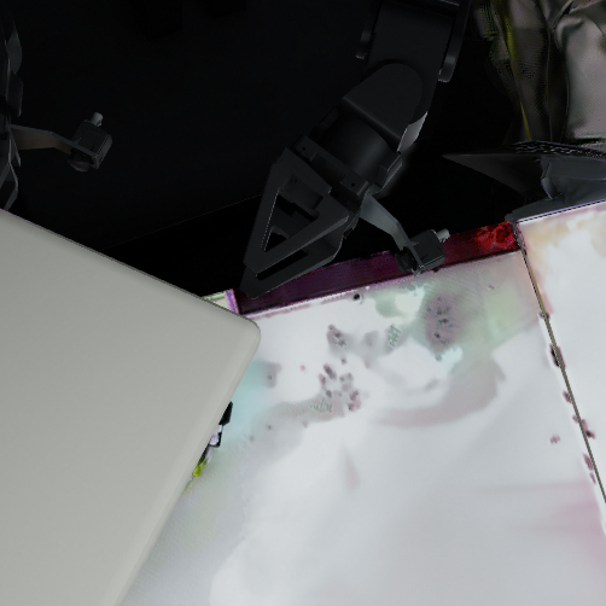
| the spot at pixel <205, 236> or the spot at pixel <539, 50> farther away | the spot at pixel <205, 236> |
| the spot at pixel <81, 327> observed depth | 1.02m |
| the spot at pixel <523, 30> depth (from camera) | 1.68m |
